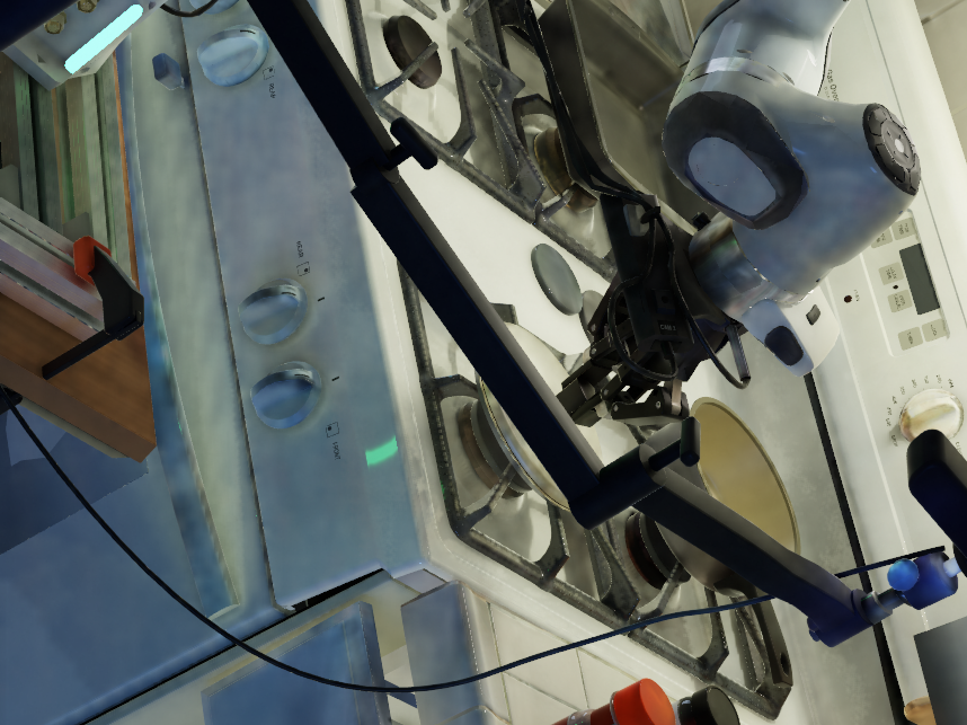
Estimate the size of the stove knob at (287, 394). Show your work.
Real size ~ 5.4 cm
Opposite edges: (260, 418), (316, 371)
Apparent size = sqrt((316 - 260)**2 + (418 - 371)**2) = 73 px
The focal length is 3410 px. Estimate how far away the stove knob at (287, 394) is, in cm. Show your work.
Distance from the camera = focal length * real size / apparent size = 3410 * 5.4 / 73 = 252.2 cm
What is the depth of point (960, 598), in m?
2.802
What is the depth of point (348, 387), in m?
2.518
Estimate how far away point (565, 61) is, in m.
2.953
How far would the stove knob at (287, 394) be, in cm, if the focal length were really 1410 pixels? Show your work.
Distance from the camera = focal length * real size / apparent size = 1410 * 5.4 / 73 = 104.3 cm
